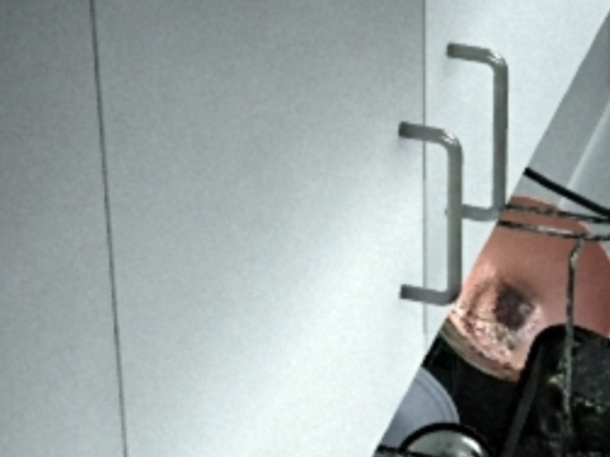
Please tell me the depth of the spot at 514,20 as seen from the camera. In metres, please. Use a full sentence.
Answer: The distance between the lens and the spot at 514,20 is 1.77 m.
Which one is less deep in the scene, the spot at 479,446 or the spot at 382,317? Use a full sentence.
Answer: Of the spot at 479,446 and the spot at 382,317, the camera is closer to the spot at 382,317.
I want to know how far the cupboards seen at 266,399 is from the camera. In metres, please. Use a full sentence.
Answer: The cupboards seen at 266,399 have a depth from the camera of 1.44 m.
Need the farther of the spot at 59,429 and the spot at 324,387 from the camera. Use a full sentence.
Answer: Of the two, the spot at 59,429 and the spot at 324,387, the farther is the spot at 324,387.
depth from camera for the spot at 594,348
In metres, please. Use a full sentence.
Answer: The picture puts the spot at 594,348 at a depth of 2.05 m.
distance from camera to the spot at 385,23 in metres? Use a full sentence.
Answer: From where the picture was taken, the spot at 385,23 is about 1.52 m away.
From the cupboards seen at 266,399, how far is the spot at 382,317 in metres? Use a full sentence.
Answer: As the crow flies, the cupboards seen at 266,399 to the spot at 382,317 is 0.18 m.
